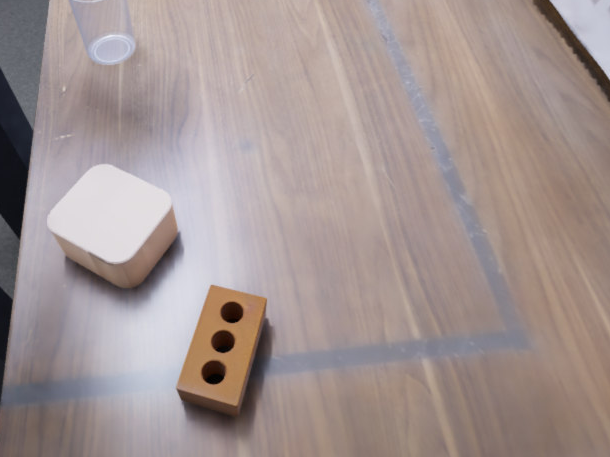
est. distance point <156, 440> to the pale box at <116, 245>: 7.1 inches.
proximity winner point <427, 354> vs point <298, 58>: Point <427, 354>.
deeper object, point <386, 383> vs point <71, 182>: Point <71, 182>.
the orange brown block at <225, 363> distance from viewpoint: 16.0 inches.
